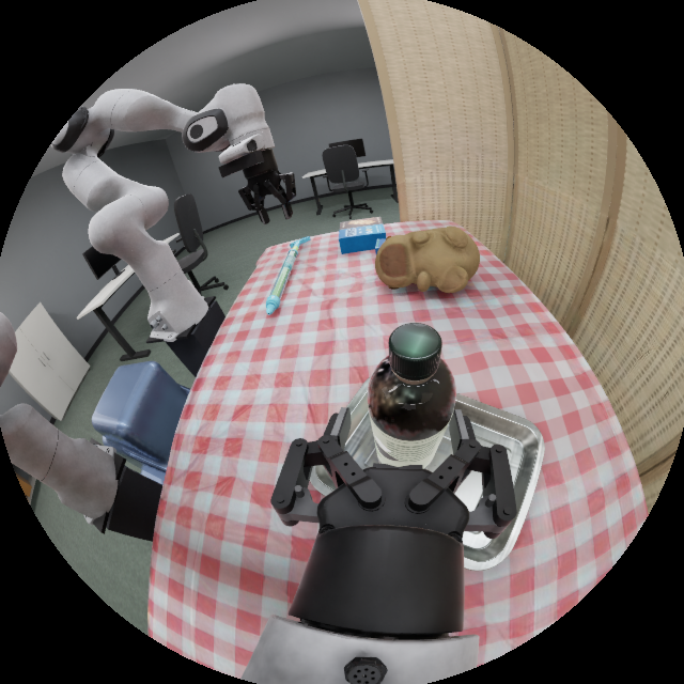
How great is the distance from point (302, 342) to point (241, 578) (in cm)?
38.1

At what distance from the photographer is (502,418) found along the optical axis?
9.41 inches

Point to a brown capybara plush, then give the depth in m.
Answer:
(425, 249), 0.389 m

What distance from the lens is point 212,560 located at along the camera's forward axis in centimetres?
18.3

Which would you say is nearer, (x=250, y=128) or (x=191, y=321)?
(x=250, y=128)

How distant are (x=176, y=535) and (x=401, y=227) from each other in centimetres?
96.3

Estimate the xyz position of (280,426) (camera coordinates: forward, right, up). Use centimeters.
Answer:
(31.5, -8.5, -11.8)

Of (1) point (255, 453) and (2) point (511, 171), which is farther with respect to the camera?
(2) point (511, 171)

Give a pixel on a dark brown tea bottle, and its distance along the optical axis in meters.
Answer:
(398, 436), 0.147 meters

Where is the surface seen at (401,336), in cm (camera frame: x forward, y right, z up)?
(12.9, 3.2, 0.3)

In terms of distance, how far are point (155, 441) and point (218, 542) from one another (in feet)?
1.080

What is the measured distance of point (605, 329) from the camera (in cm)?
36.4

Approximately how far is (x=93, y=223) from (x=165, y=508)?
0.538m

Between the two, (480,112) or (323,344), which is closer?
(323,344)

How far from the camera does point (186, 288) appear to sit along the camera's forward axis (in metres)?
0.526

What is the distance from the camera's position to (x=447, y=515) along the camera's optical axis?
0.094 meters

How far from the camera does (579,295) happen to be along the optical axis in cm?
45.1

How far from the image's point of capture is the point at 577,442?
193 millimetres

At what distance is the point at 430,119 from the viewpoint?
1.710 ft
